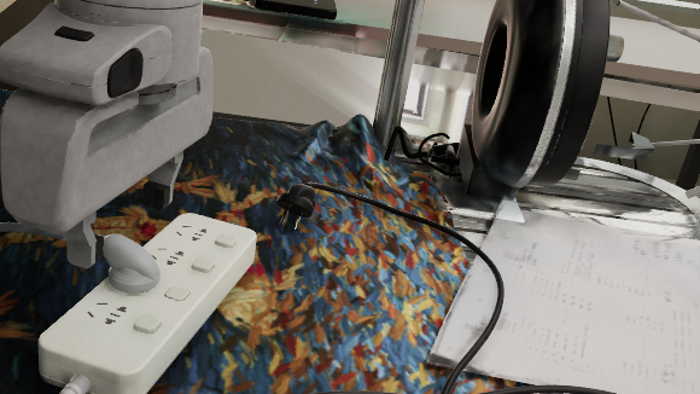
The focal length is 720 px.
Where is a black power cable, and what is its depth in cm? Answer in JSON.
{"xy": [488, 331], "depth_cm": 55.5}
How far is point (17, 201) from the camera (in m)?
0.40
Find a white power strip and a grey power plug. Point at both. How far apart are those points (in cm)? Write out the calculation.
White power strip: at (101, 341), depth ~ 45.8 cm
Grey power plug: at (135, 261), depth ~ 50.7 cm
Offset across the image ~ 4.6 cm
Depth offset = 50.7 - 45.8 = 4.9 cm
Total distance = sqrt(offset across the image**2 + depth offset**2) = sqrt(4.6**2 + 4.9**2) = 6.7 cm
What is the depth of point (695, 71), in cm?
156.9
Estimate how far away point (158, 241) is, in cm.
57.8
